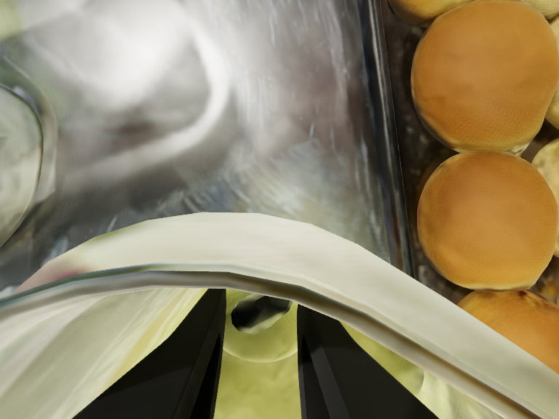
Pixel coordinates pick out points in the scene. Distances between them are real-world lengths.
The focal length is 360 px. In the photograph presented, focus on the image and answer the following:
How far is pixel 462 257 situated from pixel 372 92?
120mm

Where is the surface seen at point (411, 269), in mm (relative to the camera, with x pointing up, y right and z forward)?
(-36, 78, 215)

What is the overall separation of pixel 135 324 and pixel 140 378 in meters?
0.057

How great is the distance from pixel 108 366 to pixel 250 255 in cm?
10.1

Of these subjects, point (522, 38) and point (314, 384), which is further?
point (522, 38)

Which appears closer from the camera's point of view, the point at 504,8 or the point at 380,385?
the point at 380,385

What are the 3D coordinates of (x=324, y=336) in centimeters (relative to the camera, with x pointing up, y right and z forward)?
(-2.7, 1.0, 7.8)

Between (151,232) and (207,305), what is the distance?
0.040 m

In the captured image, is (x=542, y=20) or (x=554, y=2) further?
(x=554, y=2)

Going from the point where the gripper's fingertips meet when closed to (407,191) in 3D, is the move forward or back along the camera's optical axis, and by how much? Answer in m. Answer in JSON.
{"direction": "forward", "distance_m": 0.135}

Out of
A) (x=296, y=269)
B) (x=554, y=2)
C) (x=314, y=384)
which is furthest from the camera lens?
(x=554, y=2)

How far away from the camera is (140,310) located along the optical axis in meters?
0.103

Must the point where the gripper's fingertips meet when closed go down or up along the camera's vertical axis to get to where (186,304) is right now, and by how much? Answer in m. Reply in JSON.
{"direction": "down", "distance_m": 0.024}

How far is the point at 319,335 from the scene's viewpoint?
7.8 centimetres

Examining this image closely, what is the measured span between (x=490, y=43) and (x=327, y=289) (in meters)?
0.220

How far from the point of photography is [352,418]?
5.5 centimetres

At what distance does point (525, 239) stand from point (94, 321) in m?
0.206

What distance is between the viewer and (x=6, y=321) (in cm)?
3.5

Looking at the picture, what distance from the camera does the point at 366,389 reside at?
6.1cm

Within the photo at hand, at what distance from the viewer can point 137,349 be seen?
15.5 centimetres

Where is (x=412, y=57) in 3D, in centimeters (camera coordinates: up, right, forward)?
(10.3, 9.1, 24.8)

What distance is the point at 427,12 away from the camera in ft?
0.734

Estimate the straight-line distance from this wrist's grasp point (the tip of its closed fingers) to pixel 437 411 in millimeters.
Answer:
137

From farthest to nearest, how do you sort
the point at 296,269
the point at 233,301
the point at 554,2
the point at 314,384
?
1. the point at 554,2
2. the point at 233,301
3. the point at 314,384
4. the point at 296,269

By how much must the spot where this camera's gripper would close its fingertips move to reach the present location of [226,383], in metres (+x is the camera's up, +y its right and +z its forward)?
(-0.083, -0.028, 0.116)

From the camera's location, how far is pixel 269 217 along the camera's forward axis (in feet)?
0.179

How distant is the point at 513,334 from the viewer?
0.652 feet
